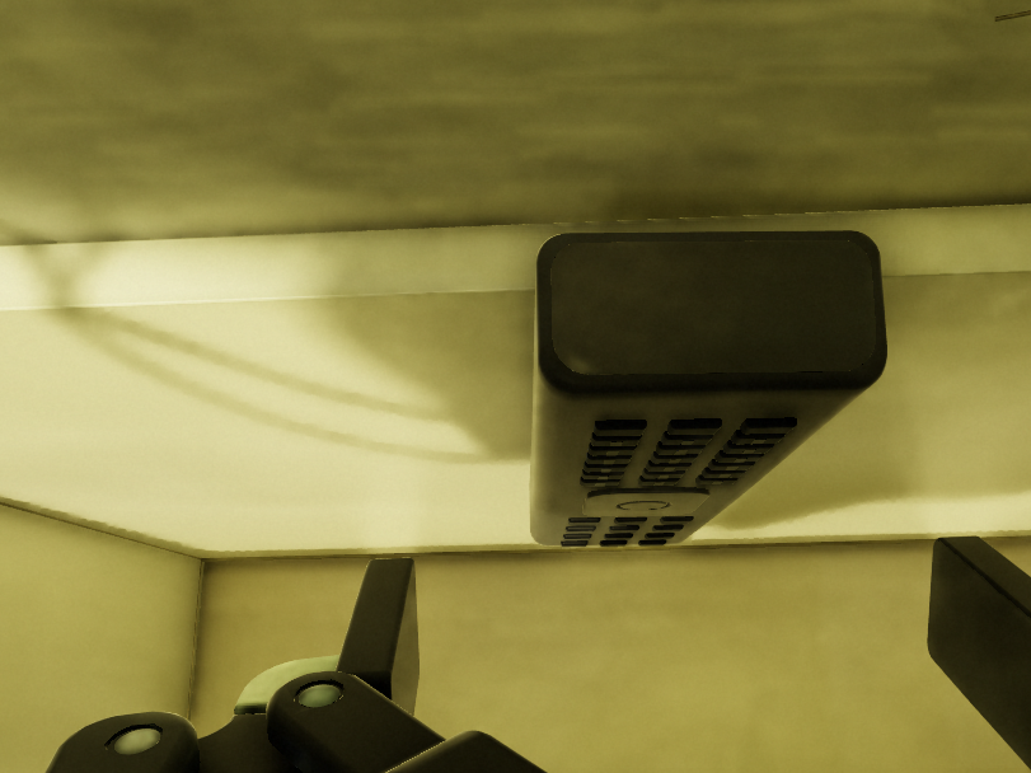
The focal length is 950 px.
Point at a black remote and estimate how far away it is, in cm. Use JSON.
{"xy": [680, 427], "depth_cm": 15.7}
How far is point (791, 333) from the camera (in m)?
0.142
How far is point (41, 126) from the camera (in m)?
0.139
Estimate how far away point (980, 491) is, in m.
0.378
